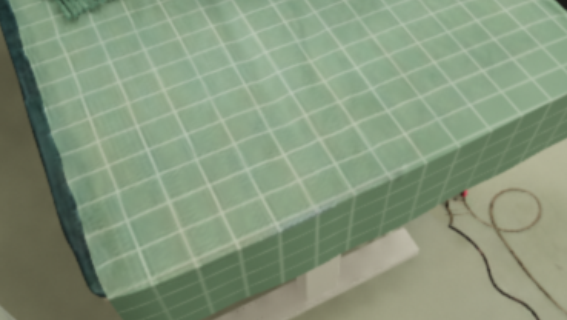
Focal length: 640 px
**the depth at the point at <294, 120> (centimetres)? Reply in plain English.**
The z-distance from the camera to the point at <294, 120> is 79.3cm.

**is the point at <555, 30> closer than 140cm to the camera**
yep

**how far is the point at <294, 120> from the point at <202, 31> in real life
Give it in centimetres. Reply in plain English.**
A straight line from the point at <202, 31> to the point at <294, 120> would be 20.2cm long.

